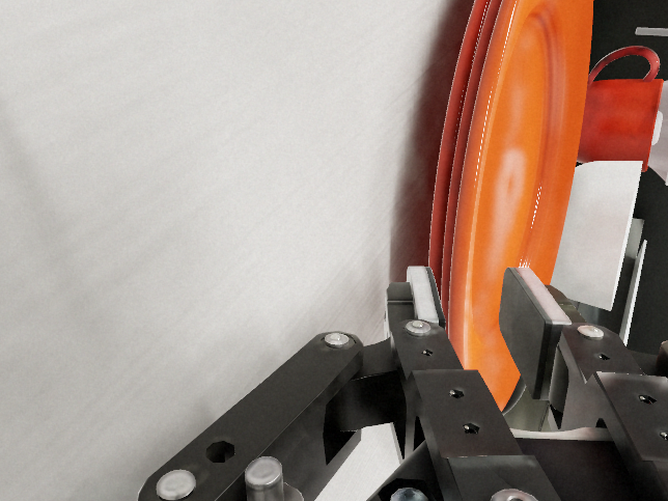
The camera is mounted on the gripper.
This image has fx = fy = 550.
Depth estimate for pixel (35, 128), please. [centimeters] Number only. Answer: 8.5
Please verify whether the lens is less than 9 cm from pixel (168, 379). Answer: no
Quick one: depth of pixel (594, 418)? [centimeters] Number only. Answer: 9.9
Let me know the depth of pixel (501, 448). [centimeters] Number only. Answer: 8.1
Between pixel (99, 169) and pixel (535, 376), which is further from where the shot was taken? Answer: pixel (535, 376)
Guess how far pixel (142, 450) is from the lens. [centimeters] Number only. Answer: 11.7
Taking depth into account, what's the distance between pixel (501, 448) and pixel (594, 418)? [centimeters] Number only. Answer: 2.9
